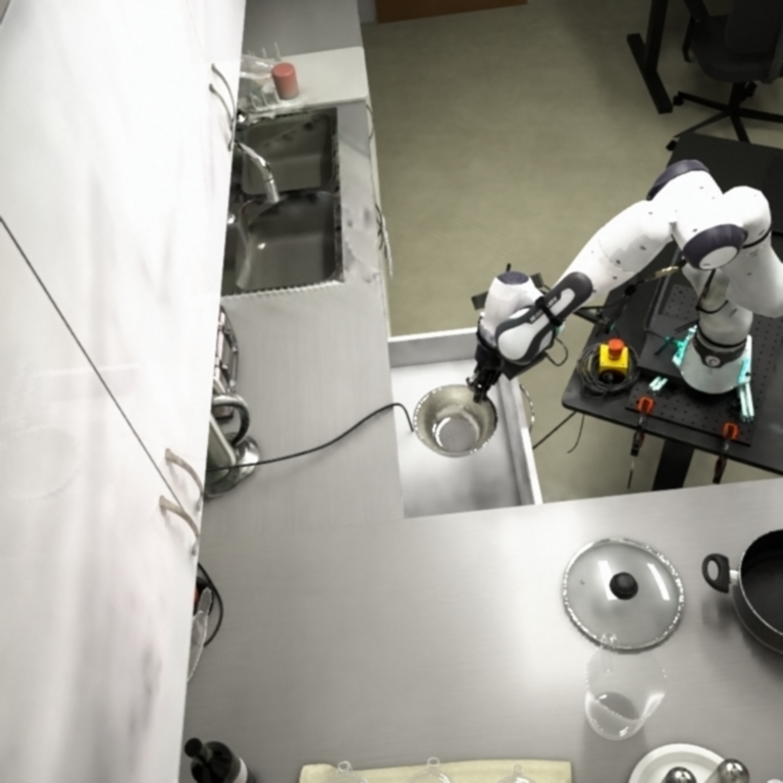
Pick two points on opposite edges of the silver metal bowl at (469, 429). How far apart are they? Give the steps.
Actual size ≈ 19.6 cm
Edges: (418, 402), (490, 438)
Apparent size = √((490 − 418)² + (438 − 402)²) = 80 px
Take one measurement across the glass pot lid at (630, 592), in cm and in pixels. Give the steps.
Actual size ≈ 24.6 cm
Edges: (562, 584), (682, 598)
Apparent size = √((682 − 562)² + (598 − 584)²) = 121 px
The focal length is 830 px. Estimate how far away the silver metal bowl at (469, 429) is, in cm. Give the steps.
Distance from the camera = focal length × actual size ÷ apparent size = 830 × 19.6 ÷ 80 = 203.4 cm
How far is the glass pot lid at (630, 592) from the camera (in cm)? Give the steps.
Distance from the camera = focal length × actual size ÷ apparent size = 830 × 24.6 ÷ 121 = 168.7 cm
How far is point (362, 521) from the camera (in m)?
1.931
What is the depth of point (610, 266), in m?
1.565
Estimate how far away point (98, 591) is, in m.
0.968
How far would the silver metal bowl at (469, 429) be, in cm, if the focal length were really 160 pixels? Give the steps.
Distance from the camera = focal length × actual size ÷ apparent size = 160 × 19.6 ÷ 80 = 39.2 cm
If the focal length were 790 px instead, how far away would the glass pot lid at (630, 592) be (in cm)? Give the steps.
Distance from the camera = focal length × actual size ÷ apparent size = 790 × 24.6 ÷ 121 = 160.6 cm
